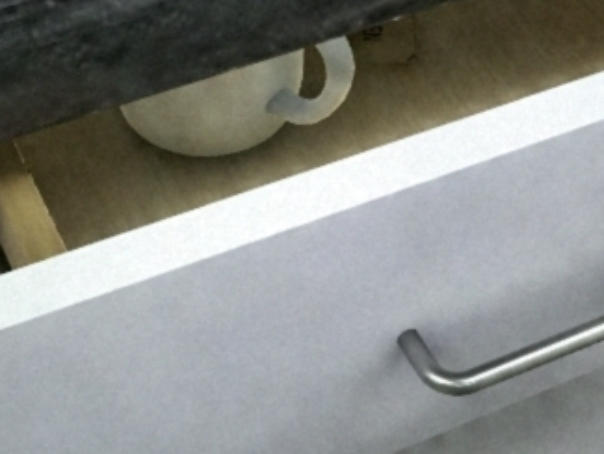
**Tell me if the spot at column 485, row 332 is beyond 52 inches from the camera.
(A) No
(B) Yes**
(A) No

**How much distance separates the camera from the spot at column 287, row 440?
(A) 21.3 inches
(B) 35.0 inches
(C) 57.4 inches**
(A) 21.3 inches

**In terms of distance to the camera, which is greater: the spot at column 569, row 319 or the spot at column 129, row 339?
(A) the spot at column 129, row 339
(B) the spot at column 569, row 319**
(B) the spot at column 569, row 319

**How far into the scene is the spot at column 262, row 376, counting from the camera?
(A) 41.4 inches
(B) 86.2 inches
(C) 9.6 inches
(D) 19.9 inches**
(D) 19.9 inches

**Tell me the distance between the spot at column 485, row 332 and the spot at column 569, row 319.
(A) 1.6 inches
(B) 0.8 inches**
(A) 1.6 inches

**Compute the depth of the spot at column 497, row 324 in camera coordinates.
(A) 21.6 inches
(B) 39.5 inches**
(A) 21.6 inches

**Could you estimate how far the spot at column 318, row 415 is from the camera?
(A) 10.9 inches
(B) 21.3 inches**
(B) 21.3 inches

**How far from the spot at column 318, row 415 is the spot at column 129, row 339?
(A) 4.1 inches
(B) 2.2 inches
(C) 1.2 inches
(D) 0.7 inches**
(A) 4.1 inches

